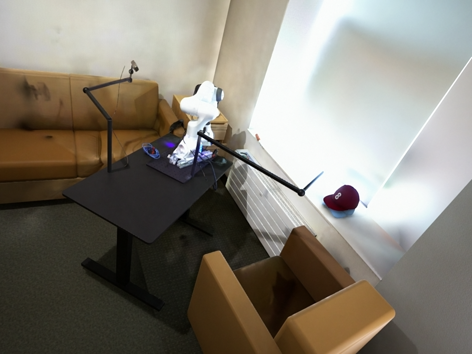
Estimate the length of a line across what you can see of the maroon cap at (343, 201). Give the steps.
Real size: about 15.6 cm
Opposite edges: (336, 189), (349, 209)
Size in pixels = sqrt((349 - 336)^2 + (209 - 189)^2) = 24 px
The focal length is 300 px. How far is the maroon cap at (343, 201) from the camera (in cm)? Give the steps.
Depth = focal length * real size / size in pixels = 300 * 15.6 / 24 = 195.0 cm
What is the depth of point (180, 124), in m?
2.614
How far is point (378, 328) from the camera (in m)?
1.357
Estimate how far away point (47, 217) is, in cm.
237.0
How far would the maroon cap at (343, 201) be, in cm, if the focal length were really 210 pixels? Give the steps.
Depth = focal length * real size / size in pixels = 210 * 15.6 / 24 = 136.5 cm
